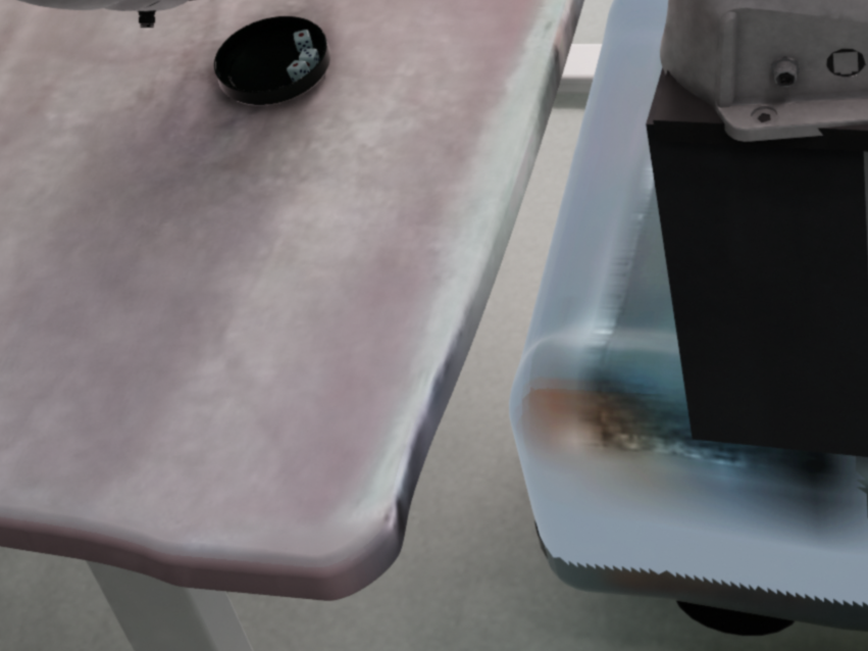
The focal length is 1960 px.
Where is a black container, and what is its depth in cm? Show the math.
Pixel: (244, 65)
Opposite edges: (217, 79), (327, 42)
Apparent size = sqrt((327 - 217)**2 + (79 - 42)**2) = 116 px
Real size ~ 8.3 cm
Depth = focal length * real size / apparent size = 1960 * 8.3 / 116 = 140.2 cm
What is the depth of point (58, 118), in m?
1.409
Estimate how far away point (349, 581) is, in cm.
110.3
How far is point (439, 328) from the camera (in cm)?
119.7
